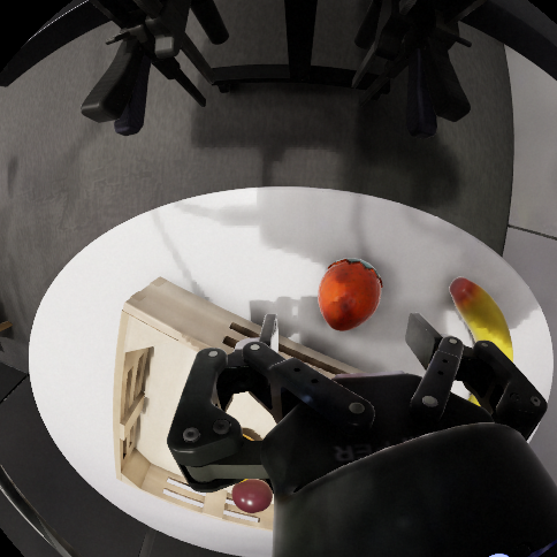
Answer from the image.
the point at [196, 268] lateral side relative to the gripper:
left
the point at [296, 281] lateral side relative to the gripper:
left
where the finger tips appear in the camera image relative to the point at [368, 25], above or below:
below
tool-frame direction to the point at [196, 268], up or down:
up
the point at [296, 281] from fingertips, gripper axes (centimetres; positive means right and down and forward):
-3.1, -1.7, 2.7
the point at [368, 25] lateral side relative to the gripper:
right
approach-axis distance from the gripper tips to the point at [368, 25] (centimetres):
8.8
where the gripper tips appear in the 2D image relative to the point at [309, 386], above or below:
above
